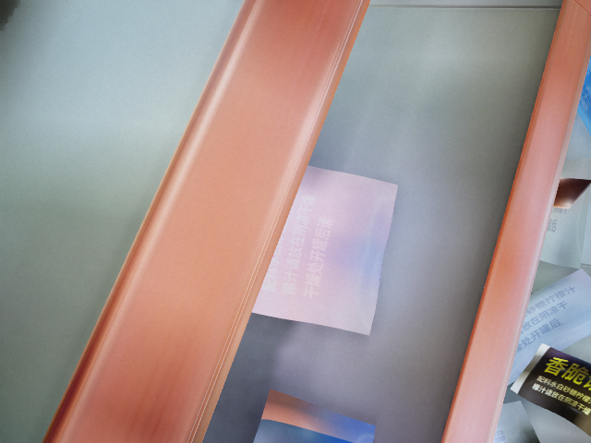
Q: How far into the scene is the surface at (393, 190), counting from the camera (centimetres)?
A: About 60.7 centimeters
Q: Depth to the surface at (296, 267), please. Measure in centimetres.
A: About 59.0 centimeters
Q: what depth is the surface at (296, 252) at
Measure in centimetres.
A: About 59.5 centimeters
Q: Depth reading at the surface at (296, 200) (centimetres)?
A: About 62.0 centimeters
